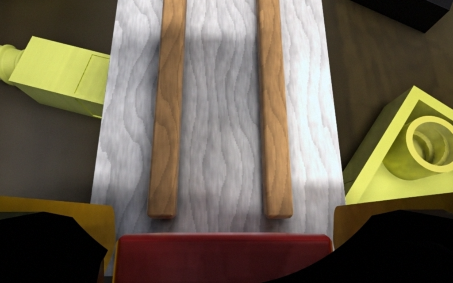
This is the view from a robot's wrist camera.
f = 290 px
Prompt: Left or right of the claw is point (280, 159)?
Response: That's right.

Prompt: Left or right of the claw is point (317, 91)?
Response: That's right.

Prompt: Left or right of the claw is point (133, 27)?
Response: That's left.

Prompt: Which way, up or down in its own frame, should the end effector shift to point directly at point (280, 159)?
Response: It's up in the gripper's frame.

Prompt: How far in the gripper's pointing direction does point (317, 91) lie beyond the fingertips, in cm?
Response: Around 3.9 cm forward.

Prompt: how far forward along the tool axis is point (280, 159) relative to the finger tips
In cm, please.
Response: About 1.6 cm along the axis.

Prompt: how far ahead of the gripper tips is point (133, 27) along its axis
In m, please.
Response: Around 0.049 m forward.

